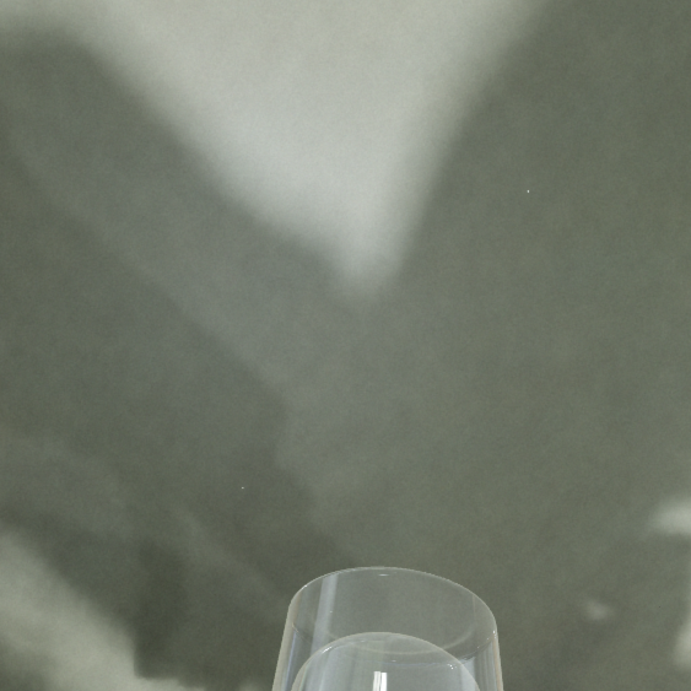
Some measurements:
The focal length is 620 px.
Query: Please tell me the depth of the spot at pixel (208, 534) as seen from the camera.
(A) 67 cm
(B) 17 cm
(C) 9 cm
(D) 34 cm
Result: B
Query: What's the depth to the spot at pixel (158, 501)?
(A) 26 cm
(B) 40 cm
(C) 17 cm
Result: C
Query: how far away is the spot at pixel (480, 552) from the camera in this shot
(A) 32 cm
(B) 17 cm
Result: B
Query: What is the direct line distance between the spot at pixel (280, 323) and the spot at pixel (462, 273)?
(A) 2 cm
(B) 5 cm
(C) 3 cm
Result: B
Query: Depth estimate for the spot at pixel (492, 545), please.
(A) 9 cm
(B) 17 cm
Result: B
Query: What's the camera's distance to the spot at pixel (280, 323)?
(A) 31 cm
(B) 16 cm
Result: B
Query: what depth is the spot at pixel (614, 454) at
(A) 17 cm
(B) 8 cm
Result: A
